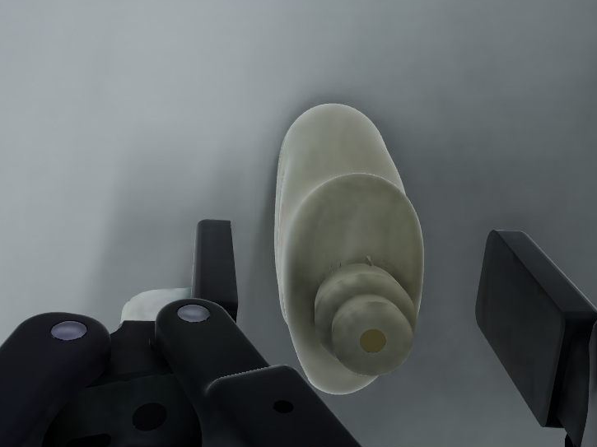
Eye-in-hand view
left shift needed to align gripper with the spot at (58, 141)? Yes
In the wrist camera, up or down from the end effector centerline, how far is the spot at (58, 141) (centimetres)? up by 0.5
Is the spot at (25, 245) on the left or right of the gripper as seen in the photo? left
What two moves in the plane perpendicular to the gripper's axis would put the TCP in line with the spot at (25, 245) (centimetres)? left by 8.4 / down by 2.6
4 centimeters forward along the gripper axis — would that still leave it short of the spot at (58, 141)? Yes
